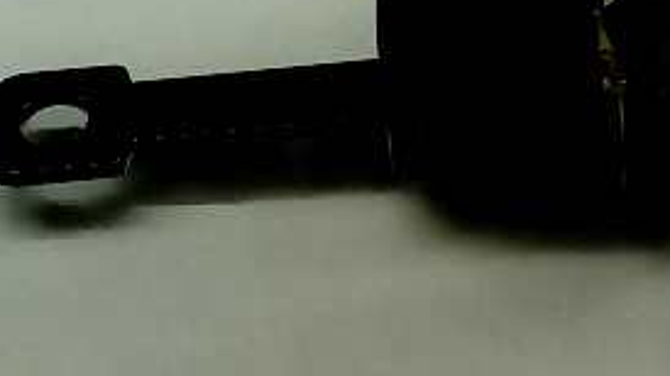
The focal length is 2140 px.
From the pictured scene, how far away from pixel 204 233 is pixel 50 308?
0.115ft

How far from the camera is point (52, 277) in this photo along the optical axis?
43.5 centimetres

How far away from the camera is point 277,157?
452 millimetres

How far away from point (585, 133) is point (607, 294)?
33 millimetres

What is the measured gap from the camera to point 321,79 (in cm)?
44.3

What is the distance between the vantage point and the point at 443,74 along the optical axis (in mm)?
420

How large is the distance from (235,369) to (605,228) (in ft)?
0.266

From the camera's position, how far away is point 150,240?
17.30 inches

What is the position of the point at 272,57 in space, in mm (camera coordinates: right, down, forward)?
(-14, -29, 471)

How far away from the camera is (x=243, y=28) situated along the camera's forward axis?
0.477m

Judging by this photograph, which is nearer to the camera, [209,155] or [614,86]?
[614,86]

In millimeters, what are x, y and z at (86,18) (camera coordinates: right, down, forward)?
(-56, -38, 481)

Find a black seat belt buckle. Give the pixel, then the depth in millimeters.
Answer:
(500, 67), 417 millimeters

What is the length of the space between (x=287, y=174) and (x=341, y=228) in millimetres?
19

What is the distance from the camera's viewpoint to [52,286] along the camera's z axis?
0.433 m

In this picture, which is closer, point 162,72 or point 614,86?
point 614,86

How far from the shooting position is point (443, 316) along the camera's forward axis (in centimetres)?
42.3

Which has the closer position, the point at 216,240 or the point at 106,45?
the point at 216,240
